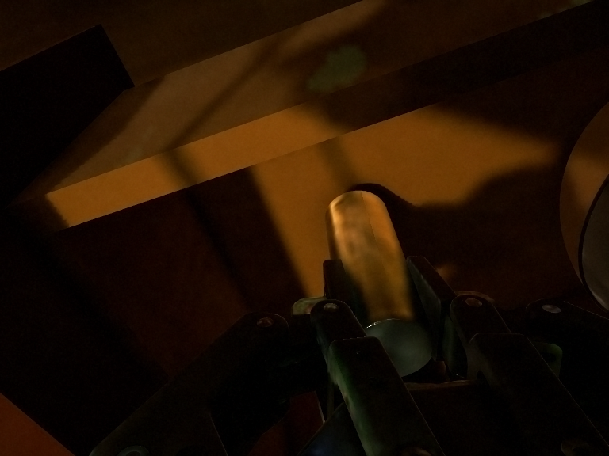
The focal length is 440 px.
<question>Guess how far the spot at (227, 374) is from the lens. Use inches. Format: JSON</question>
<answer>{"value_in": 3.7}</answer>
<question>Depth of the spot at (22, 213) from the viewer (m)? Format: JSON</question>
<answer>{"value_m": 0.107}</answer>
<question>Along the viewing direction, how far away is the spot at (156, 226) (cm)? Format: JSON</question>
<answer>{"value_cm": 16.8}</answer>
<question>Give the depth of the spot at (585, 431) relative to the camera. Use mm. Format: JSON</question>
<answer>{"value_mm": 72}</answer>
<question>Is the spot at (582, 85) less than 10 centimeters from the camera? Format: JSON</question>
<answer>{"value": false}</answer>
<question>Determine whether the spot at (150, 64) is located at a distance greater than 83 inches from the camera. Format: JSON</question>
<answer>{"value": false}</answer>
